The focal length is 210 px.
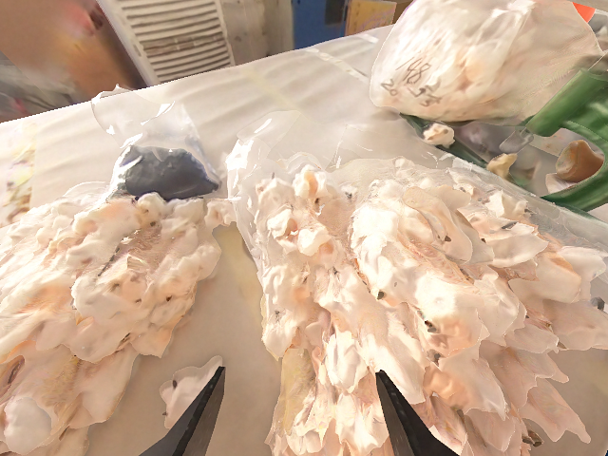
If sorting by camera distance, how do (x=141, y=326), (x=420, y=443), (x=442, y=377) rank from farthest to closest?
(x=141, y=326)
(x=442, y=377)
(x=420, y=443)

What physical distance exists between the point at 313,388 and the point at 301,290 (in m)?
0.101

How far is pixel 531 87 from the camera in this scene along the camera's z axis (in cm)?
34.9

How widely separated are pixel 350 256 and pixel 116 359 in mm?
294

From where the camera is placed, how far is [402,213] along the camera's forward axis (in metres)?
0.231

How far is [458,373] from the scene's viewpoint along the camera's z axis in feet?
0.508

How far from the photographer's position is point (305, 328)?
0.234 m

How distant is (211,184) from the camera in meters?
0.386

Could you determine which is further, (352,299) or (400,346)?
(352,299)

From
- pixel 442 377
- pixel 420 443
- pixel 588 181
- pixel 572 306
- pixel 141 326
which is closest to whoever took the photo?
pixel 420 443

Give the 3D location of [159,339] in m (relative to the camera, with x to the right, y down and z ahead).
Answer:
(-0.184, 0.142, 0.261)

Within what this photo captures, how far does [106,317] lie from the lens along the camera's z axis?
0.210 metres

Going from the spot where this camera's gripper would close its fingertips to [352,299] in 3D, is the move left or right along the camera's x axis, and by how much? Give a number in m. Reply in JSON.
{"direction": "right", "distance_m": 0.051}

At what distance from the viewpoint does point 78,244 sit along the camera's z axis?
255mm

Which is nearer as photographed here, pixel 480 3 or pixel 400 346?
pixel 400 346

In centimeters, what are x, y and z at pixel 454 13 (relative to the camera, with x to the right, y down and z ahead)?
(27.1, -38.6, 37.1)

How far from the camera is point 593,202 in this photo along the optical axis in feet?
0.960

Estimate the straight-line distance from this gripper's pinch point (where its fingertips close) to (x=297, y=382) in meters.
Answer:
0.169

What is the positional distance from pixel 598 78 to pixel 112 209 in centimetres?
66.3

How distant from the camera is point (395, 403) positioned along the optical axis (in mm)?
74

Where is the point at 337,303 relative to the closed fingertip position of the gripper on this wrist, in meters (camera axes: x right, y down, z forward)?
(0.037, 0.016, 0.122)

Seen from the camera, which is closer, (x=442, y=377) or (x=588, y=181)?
(x=442, y=377)

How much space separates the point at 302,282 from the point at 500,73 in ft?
1.630

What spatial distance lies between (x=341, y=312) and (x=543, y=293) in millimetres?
199

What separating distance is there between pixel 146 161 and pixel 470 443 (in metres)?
0.555

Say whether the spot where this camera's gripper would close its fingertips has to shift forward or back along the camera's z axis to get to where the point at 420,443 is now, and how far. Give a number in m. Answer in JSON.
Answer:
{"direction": "back", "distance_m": 0.035}

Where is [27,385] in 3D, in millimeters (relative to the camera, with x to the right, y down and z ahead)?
(-251, 142, 186)
